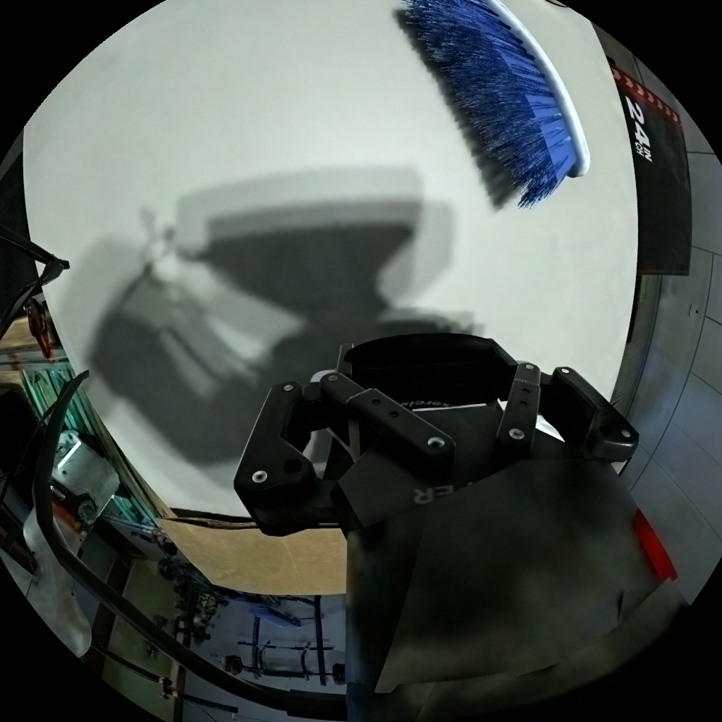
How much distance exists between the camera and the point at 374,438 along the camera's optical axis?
0.106 meters

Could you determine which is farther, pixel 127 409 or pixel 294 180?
pixel 127 409

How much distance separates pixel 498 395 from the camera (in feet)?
0.451

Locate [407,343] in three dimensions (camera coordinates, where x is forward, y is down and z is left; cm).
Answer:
(14.6, -0.9, -2.4)

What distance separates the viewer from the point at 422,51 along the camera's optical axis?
0.346ft

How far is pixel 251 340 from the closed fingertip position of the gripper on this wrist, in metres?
0.114

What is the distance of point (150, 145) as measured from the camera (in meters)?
0.116

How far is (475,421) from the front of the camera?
0.091m

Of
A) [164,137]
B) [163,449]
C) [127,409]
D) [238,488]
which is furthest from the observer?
[163,449]

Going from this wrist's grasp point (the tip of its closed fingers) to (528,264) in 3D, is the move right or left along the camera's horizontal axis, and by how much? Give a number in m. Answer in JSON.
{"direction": "right", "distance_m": 0.096}

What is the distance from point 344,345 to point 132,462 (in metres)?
0.298

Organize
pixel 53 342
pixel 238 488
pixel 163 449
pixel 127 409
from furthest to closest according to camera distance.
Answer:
pixel 53 342 > pixel 163 449 > pixel 127 409 > pixel 238 488

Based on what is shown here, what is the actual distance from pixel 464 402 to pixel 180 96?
0.271 metres

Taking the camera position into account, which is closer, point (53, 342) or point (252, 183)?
point (252, 183)

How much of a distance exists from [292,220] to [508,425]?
6.35 inches

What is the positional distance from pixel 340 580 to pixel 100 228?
0.549 m

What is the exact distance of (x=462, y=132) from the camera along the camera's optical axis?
0.453 ft

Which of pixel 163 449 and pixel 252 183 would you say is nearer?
pixel 252 183

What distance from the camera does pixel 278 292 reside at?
179mm

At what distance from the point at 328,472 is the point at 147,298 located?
190 mm

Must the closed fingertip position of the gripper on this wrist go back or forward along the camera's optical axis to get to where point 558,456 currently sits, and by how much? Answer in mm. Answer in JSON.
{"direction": "back", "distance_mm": 101}

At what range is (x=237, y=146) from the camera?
0.131m

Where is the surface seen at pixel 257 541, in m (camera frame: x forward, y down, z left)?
(0.303, 0.237, 0.136)

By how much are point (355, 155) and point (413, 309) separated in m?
0.112

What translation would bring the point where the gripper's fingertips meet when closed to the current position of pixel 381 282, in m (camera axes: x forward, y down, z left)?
(0.011, -0.045, 0.020)

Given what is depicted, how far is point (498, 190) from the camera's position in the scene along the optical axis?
158mm

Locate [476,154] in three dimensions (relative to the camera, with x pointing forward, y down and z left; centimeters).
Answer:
(14.6, -14.0, -7.8)
